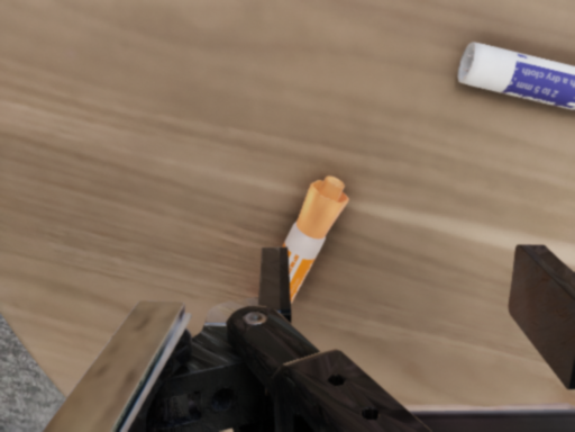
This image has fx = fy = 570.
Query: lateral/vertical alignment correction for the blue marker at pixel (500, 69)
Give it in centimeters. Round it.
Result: 6 cm to the right and 5 cm up in the gripper's frame.
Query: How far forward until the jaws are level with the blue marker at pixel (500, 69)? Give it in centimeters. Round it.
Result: About 9 cm.
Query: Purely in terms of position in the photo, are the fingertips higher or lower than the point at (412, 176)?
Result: The fingertips are lower in the photo.
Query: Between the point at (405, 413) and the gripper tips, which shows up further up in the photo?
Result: The gripper tips are further up in the photo.
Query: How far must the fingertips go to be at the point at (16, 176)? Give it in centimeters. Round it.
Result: About 20 cm.
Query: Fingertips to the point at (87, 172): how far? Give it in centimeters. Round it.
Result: 18 cm.
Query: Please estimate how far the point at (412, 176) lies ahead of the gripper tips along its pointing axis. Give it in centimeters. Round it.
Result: 11 cm more.
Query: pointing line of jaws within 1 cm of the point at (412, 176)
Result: No
